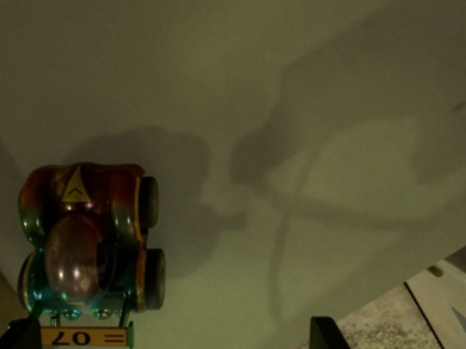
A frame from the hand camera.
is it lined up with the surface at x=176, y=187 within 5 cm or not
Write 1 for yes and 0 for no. 1
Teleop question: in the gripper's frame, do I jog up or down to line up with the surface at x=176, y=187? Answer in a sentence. In gripper coordinates, the vertical direction toward the surface at x=176, y=187 is up.
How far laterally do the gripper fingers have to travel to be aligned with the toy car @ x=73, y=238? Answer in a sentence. Compared with the fingertips, the toy car @ x=73, y=238 sits off to the side by 4.2 cm to the left.
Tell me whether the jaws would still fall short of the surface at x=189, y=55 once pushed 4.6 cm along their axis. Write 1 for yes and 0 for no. 1
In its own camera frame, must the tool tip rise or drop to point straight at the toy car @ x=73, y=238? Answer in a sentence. In my own camera frame, to point at the toy car @ x=73, y=238 I have to go up.
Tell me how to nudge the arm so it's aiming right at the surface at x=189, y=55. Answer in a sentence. The end effector points straight at the surface at x=189, y=55 after shifting 0.2 cm to the right and 10.2 cm up.
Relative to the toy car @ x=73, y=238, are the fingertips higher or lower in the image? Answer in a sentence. In the image, the fingertips appear lower than the toy car @ x=73, y=238.
